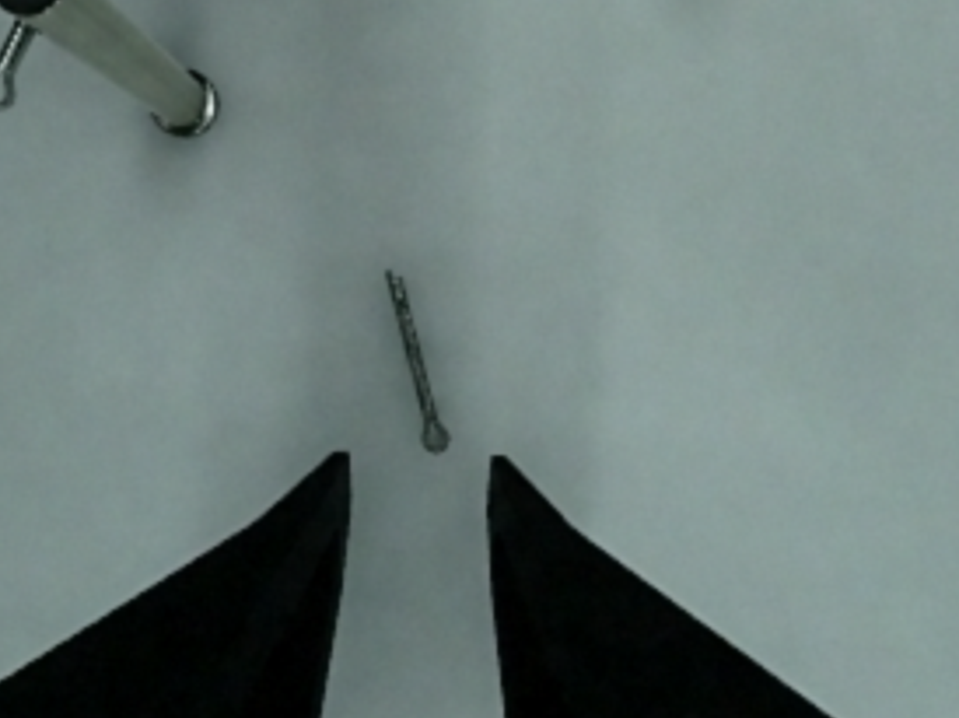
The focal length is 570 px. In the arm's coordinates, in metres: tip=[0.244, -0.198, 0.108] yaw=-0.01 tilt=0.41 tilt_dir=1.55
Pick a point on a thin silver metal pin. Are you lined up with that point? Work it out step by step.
Thin silver metal pin: pixel (78, 8)
Spot straight below the gripper: (421, 426)
Error right in the picture ≈ -0.060 m
Error up in the picture ≈ 0.084 m
Picture right, in the arm's axes = (cos(yaw), sin(yaw)) = (cos(-0.01), sin(-0.01)) = (1.000, -0.010)
Picture up, in the arm's axes = (-sin(yaw), cos(yaw)) = (0.010, 1.000)
Move = error right × picture right + error up × picture up = -0.060 × (1.000, -0.010) + 0.084 × (0.010, 1.000) = (-0.059, 0.085) m
Goal = tip + move = (0.244, -0.198) + (-0.059, 0.085) = (0.185, -0.113) m
Length of the move = √((-0.059)² + 0.085²) = 0.103 m
Lined up (within 0.02 m)? 0.103 ≥ 0.02, so no
